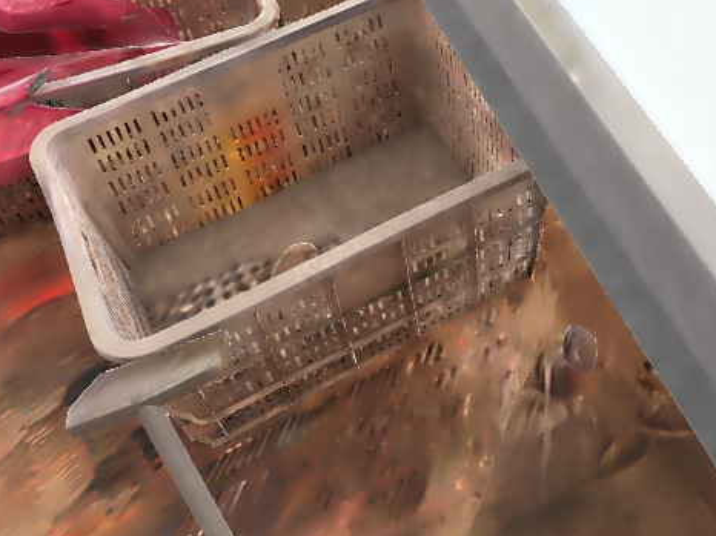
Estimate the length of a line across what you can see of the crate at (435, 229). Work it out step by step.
Actual span: about 43.0 cm
Edges: (207, 58), (368, 363)
Span in the image = sqrt((368 - 207)^2 + (363 - 58)^2) = 345 px
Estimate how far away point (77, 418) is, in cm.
101.0
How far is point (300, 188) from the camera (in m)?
1.508
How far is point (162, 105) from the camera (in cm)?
133.0
